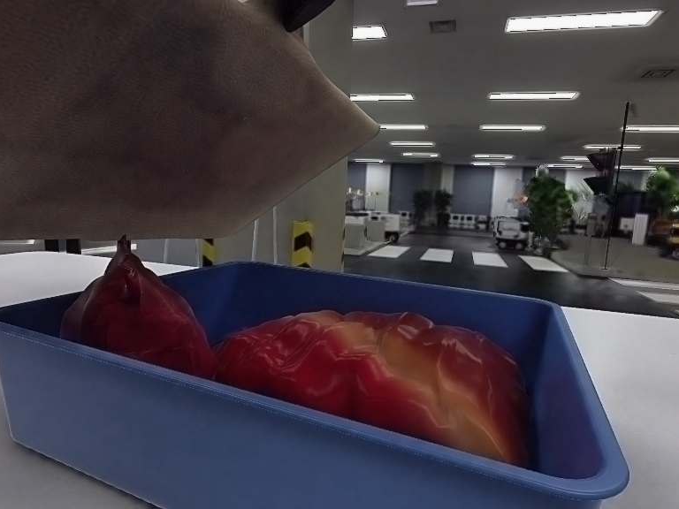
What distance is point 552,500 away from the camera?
0.10 meters

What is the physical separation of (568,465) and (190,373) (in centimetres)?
18.1

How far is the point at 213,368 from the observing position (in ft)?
0.78

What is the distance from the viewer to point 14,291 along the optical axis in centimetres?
51.9

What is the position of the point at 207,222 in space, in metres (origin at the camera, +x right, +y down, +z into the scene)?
(-0.120, -0.030, 0.363)

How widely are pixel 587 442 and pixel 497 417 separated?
62 mm

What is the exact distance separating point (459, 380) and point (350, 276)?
0.533 feet

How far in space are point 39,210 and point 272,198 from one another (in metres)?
0.19

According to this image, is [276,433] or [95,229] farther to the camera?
[95,229]

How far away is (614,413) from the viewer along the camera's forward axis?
260mm

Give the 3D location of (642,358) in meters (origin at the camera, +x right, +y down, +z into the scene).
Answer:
(0.298, 0.102, 0.359)

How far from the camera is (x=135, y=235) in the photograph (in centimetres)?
31.8

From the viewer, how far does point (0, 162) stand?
0.578ft

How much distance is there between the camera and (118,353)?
190 millimetres

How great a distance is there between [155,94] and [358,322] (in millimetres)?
177

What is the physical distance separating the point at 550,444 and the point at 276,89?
0.24 metres

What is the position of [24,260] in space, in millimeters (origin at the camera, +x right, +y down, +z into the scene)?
(-549, 10, 716)

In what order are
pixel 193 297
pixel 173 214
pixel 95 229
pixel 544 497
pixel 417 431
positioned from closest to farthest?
pixel 544 497
pixel 417 431
pixel 95 229
pixel 173 214
pixel 193 297

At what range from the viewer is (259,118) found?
241mm

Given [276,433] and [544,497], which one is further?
[276,433]

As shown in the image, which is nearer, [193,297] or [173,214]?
[173,214]

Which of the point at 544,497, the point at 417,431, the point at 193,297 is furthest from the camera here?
the point at 193,297

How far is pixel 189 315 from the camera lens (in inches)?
9.66
